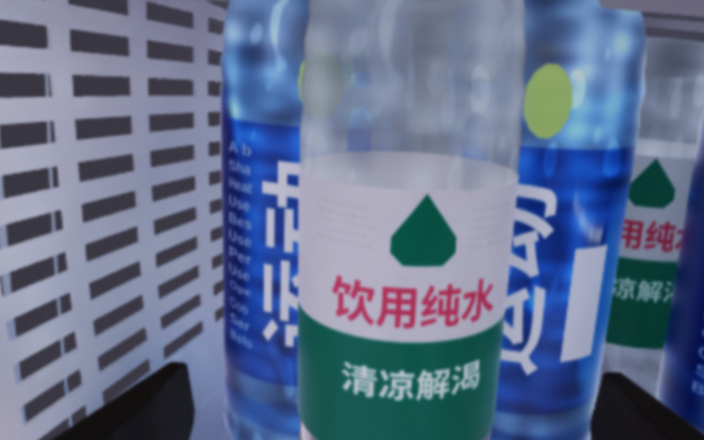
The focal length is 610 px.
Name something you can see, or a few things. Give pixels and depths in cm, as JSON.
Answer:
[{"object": "clear water bottle", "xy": [395, 39], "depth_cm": 13.9}]

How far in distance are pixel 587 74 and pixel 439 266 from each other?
7.8cm

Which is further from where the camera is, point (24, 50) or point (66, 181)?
point (66, 181)

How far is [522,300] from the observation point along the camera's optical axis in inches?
7.73

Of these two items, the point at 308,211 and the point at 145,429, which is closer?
the point at 145,429

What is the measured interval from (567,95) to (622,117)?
22mm

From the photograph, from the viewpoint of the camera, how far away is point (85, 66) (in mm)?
207

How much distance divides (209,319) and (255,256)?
0.084m

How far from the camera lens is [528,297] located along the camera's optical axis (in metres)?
0.196

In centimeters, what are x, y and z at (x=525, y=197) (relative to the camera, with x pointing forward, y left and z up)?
(18.8, -5.4, 0.7)

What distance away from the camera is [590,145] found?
0.182 m

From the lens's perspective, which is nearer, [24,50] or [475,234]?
[475,234]

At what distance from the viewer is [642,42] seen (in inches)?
7.29

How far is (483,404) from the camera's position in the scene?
0.171 metres

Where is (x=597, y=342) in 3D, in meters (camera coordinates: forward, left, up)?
(0.209, -0.086, -0.043)

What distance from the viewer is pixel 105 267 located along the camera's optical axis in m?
0.228

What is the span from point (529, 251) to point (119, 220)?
14.7 cm

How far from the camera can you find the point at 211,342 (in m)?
0.285
